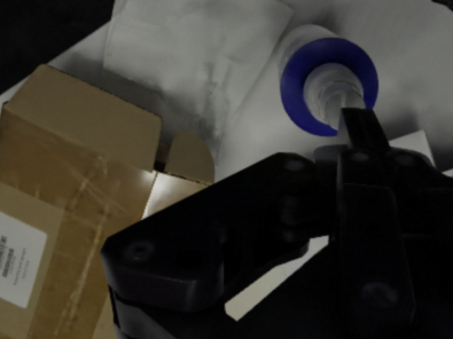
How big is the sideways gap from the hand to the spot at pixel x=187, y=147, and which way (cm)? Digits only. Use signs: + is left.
9.1
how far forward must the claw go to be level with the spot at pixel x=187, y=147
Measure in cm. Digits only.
14.7
